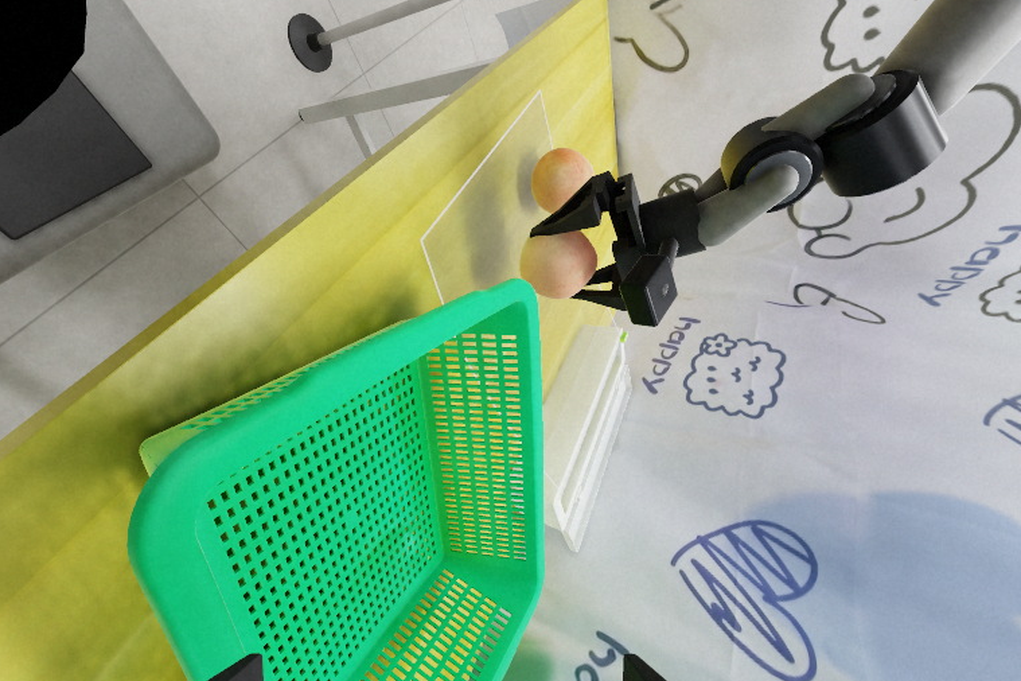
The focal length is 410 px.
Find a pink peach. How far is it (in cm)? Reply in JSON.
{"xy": [569, 272], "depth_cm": 38.5}
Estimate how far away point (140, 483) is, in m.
0.204
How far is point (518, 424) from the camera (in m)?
0.356
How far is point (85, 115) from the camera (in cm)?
55.1
